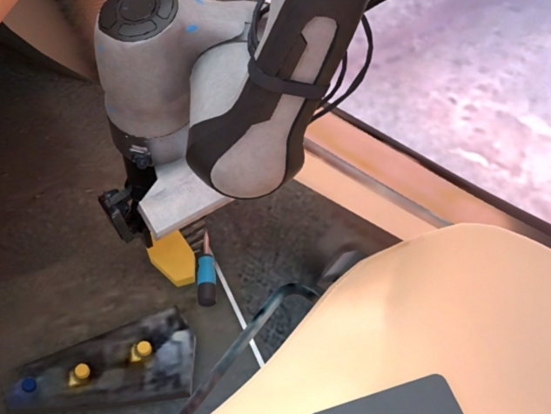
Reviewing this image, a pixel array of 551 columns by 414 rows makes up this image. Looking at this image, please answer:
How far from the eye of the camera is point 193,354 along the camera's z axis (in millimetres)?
1320

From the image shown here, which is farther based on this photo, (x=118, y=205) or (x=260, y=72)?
(x=118, y=205)

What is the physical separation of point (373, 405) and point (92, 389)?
379mm

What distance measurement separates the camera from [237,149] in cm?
102.8

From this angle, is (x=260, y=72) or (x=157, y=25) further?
(x=157, y=25)

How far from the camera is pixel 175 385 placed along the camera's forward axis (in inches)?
50.96

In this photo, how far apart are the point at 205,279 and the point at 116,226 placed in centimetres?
14.1

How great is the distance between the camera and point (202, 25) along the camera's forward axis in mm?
1063

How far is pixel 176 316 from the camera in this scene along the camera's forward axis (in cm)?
133.7

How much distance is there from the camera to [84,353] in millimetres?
1312

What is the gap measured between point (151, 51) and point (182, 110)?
98 millimetres

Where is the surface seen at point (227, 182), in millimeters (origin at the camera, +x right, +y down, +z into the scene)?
(-40, -20, 1053)

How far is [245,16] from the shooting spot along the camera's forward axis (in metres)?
1.084

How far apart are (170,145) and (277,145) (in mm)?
163

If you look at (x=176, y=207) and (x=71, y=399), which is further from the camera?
(x=71, y=399)

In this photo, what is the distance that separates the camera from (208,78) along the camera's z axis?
1066 millimetres

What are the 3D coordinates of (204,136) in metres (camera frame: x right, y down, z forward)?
(-0.059, -0.058, 1.035)
